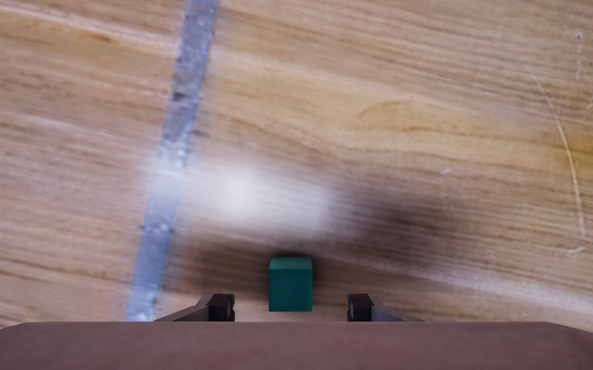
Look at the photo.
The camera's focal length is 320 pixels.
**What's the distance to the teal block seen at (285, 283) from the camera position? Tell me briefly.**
179 millimeters.

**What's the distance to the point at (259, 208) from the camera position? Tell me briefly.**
202 millimeters.

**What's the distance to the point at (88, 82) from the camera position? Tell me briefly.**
198 millimeters.

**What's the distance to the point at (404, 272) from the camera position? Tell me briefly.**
203 millimeters.

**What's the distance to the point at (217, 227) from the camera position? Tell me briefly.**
203 millimeters.

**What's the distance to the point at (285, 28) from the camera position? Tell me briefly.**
195 millimeters.

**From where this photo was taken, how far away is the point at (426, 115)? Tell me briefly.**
Somewhere near 197 millimeters.

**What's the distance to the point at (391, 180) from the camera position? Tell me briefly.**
The camera is 200 millimeters from the point at (391, 180).

